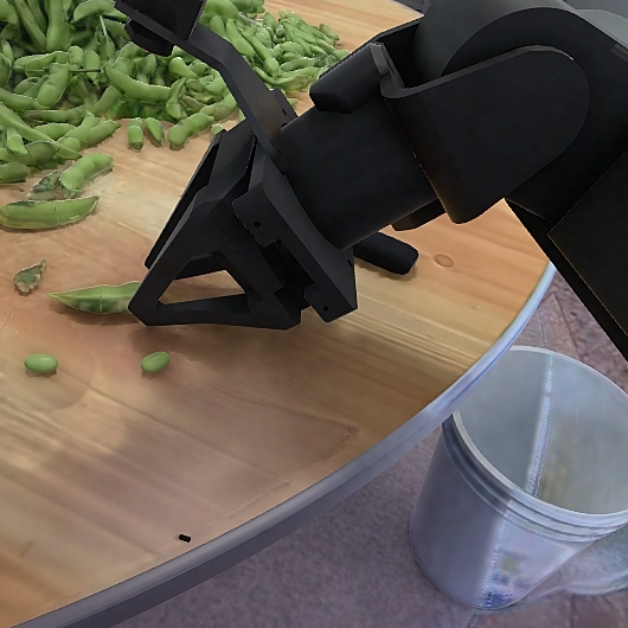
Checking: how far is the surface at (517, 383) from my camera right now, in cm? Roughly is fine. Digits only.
95

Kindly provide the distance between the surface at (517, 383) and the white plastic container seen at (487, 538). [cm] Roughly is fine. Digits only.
27

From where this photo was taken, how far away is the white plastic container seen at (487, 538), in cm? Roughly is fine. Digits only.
80

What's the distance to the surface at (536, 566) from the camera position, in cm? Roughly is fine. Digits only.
81

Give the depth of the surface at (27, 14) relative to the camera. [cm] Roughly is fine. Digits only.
41

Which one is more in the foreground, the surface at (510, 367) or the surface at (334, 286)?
surface at (334, 286)

